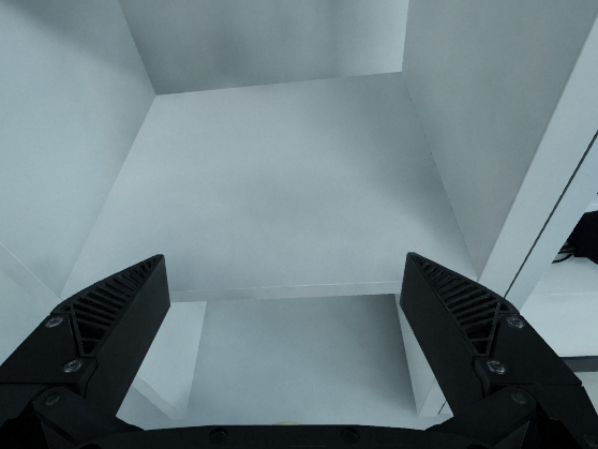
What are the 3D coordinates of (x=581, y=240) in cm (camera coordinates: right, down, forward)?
(62.6, 3.5, 87.4)

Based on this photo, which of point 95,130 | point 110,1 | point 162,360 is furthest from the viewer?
point 162,360

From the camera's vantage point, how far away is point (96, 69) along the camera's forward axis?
0.963 feet

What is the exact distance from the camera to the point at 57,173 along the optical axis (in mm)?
242

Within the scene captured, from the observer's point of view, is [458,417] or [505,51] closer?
[458,417]

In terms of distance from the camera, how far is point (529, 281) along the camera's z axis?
22.6 centimetres

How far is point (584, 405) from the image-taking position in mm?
95

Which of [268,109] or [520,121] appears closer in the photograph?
[520,121]

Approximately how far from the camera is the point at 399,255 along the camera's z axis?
0.773ft

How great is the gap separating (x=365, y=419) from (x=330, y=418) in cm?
3.7

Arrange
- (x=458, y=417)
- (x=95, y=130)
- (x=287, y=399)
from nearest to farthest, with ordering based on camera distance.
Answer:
(x=458, y=417) < (x=95, y=130) < (x=287, y=399)

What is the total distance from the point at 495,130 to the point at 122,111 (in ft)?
0.95

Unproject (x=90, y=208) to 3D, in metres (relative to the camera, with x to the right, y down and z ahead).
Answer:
(-0.152, -0.012, 0.275)

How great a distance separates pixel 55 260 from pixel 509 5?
0.911 ft

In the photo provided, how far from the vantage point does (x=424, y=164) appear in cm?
28.8

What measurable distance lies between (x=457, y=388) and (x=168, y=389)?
0.35m

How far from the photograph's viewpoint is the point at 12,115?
0.21 m

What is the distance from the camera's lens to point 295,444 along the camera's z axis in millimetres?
69

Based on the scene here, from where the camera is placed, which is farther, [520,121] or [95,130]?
[95,130]

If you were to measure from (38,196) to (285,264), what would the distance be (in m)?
0.15

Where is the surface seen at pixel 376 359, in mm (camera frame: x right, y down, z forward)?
(91, 158, 455)

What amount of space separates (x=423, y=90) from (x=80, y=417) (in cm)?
30.4

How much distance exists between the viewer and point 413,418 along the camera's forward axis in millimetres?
410
